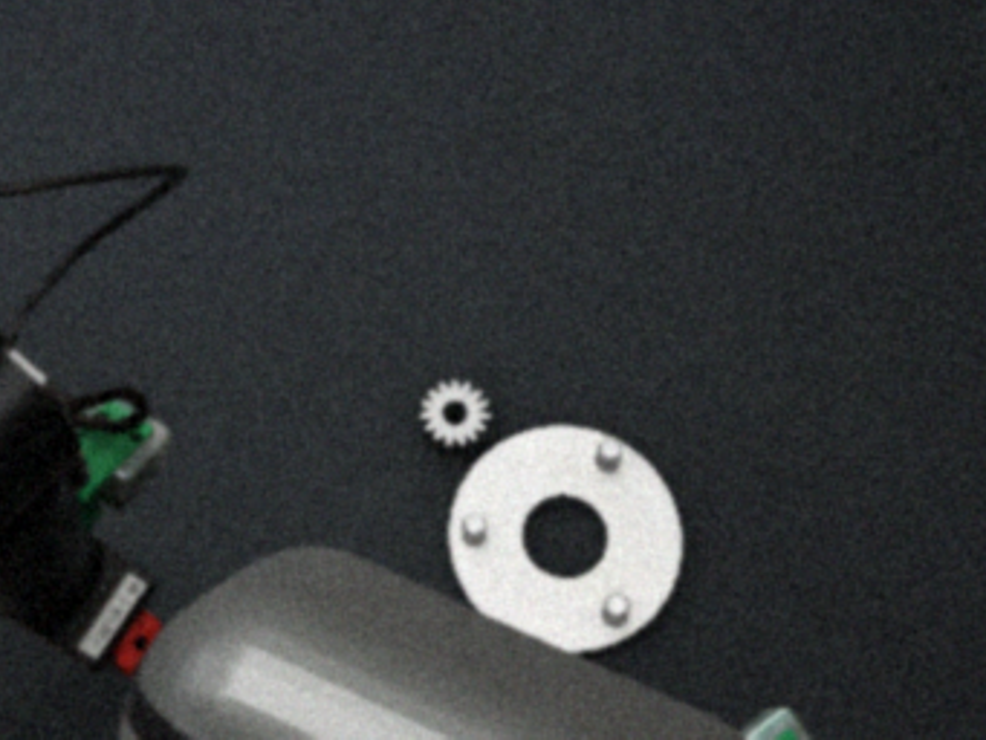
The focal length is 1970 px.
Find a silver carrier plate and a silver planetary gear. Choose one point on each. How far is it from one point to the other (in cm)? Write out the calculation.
Silver carrier plate: pixel (646, 565), depth ≈ 116.6 cm
Silver planetary gear: pixel (432, 429), depth ≈ 119.2 cm
Offset in the image plane ≈ 14.6 cm
Depth offset = 119.2 − 116.6 = 2.6 cm
Straight-line distance = √(offset in the image plane² + depth offset²) = √(14.6² + 2.6²) = 14.8 cm
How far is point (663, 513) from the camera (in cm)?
117.7
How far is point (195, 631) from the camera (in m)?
0.525
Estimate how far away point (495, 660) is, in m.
0.542
